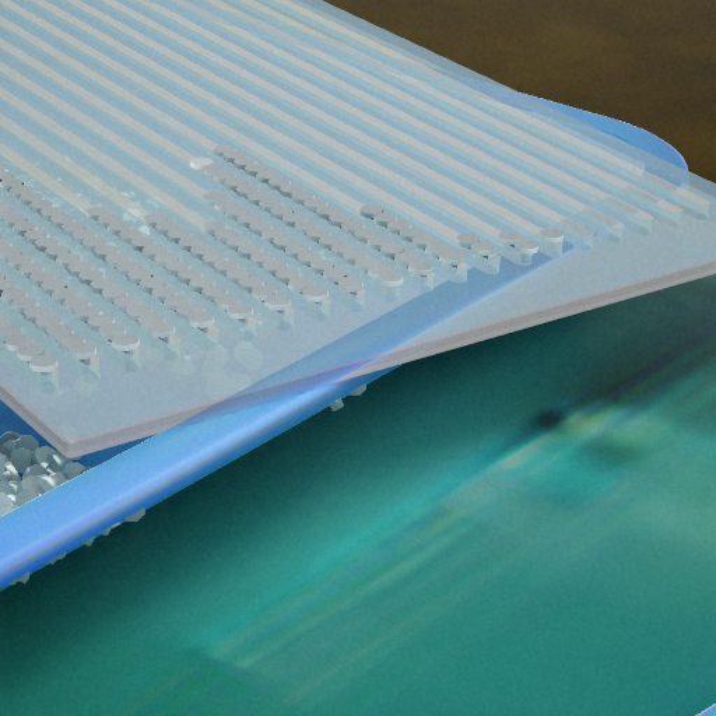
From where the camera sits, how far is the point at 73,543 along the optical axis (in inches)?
16.69

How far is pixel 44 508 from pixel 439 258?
15.1 cm

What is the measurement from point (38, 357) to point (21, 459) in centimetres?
3.0

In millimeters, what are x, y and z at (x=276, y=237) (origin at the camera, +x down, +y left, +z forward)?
(-32, 21, 545)

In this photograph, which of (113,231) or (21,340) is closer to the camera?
(21,340)

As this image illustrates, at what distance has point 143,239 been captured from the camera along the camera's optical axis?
53.9cm

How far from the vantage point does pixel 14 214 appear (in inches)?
21.70

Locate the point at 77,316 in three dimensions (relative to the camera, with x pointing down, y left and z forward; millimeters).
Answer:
(-10, 67, 499)

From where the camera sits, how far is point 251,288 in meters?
0.516

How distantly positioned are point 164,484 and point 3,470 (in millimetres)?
67

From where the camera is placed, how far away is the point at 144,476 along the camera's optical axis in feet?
1.448

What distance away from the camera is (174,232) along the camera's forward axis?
544 mm

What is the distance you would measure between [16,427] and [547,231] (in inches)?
5.89

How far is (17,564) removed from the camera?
41.2 centimetres

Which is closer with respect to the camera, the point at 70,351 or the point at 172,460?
the point at 172,460

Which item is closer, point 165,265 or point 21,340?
point 21,340

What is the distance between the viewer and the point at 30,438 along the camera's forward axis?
1.632 feet
